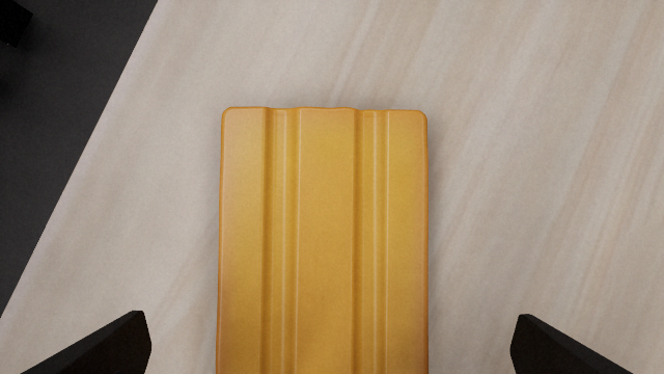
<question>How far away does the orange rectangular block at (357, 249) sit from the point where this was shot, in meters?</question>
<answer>0.135 meters</answer>
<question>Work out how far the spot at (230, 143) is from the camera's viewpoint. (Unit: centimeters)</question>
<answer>13.4 centimeters</answer>
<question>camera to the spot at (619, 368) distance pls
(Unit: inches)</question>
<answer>3.1 inches</answer>
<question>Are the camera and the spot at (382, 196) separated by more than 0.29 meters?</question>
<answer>no</answer>
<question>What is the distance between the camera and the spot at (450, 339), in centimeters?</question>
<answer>16.1 centimeters</answer>
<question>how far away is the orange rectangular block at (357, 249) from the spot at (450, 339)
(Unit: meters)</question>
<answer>0.062 meters</answer>
